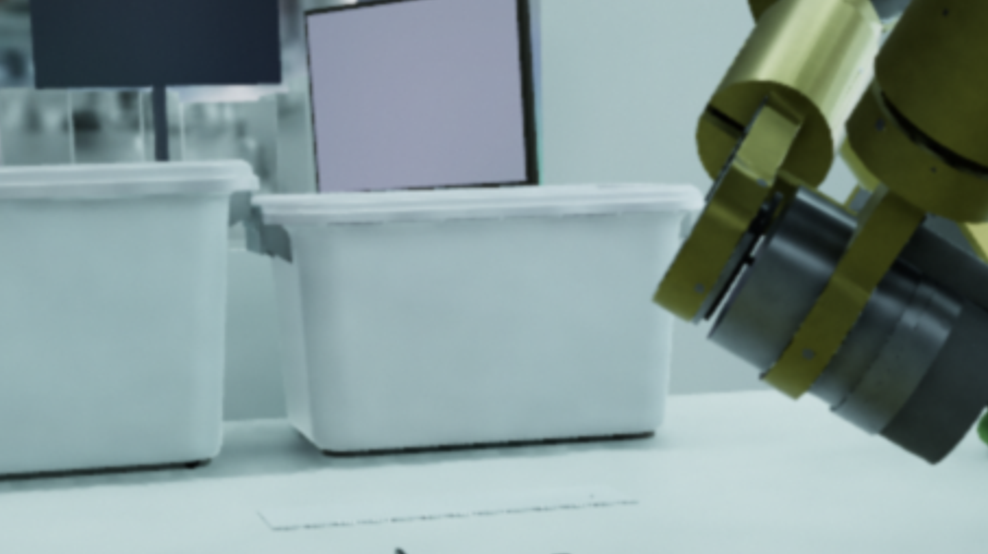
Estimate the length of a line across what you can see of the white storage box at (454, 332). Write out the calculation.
Physical size ≈ 37.3 cm
Opposite edges: (279, 331), (671, 335)
Apparent size = sqrt((671 - 279)^2 + (335 - 331)^2) = 392 px
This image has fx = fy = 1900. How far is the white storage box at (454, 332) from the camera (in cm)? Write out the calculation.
Distance from the camera = focal length * physical size / apparent size = 1900 * 37.3 / 392 = 180.8 cm
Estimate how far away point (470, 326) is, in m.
1.75
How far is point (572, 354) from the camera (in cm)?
177.5
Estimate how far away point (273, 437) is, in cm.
190.6
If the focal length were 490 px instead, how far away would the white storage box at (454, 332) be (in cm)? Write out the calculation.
Distance from the camera = focal length * physical size / apparent size = 490 * 37.3 / 392 = 46.6 cm
